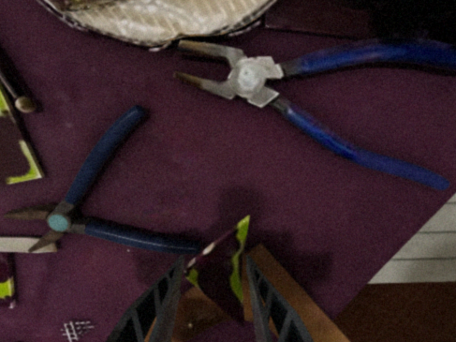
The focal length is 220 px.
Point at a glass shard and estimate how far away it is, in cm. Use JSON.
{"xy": [227, 255], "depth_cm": 12.3}
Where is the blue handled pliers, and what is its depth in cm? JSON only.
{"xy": [256, 72], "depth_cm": 11.8}
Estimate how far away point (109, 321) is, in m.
0.20
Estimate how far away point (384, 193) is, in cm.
16.1
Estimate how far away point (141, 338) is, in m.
0.08
